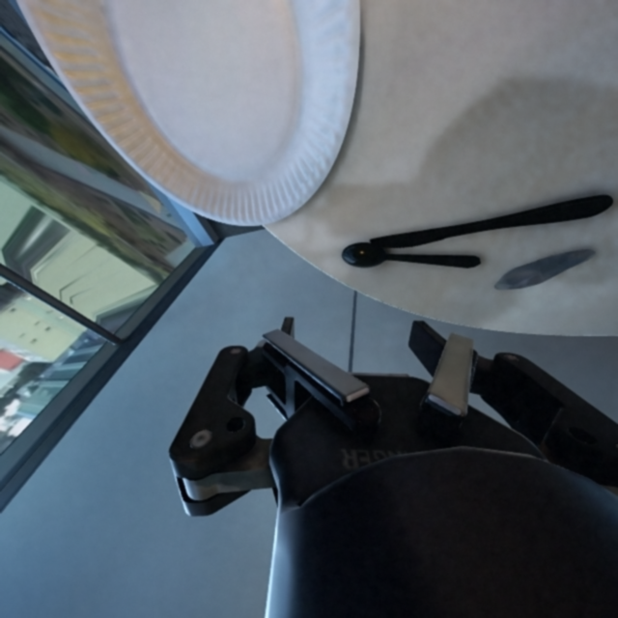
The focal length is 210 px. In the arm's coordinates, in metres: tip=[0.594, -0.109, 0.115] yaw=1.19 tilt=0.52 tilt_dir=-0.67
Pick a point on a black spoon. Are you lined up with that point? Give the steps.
Black spoon: pixel (364, 250)
Where the gripper would land: (356, 241)
Offset right in the image ≈ 0.010 m
Offset up in the image ≈ -0.004 m
Image right, in the arm's axes = (cos(yaw), sin(yaw)) = (cos(1.19), sin(1.19)) = (0.372, 0.928)
Image up, in the arm's axes = (-sin(yaw), cos(yaw)) = (-0.928, 0.372)
Move = offset right × image right + offset up × image up = 0.010 × (0.372, 0.928) + (-0.004) × (-0.928, 0.372) = (0.007, 0.008) m
Goal = tip + move = (0.594, -0.109) + (0.007, 0.008) = (0.601, -0.101) m
Length of the move = √(0.007² + 0.008²) = 0.011 m
Lined up (within 0.02 m)? 0.011 < 0.02, so yes
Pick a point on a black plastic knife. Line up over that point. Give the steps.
Black plastic knife: pixel (553, 213)
Where the gripper would land: (356, 241)
Offset right in the image ≈ 0.162 m
Offset up in the image ≈ 0.051 m
Image right, in the arm's axes = (cos(yaw), sin(yaw)) = (cos(1.19), sin(1.19)) = (0.372, 0.928)
Image up, in the arm's axes = (-sin(yaw), cos(yaw)) = (-0.928, 0.372)
Move = offset right × image right + offset up × image up = 0.162 × (0.372, 0.928) + 0.051 × (-0.928, 0.372) = (0.013, 0.169) m
Goal = tip + move = (0.594, -0.109) + (0.013, 0.169) = (0.607, 0.060) m
Length of the move = √(0.013² + 0.169²) = 0.169 m
Lined up to begin with (within 0.02 m)? 0.169 ≥ 0.02, so no
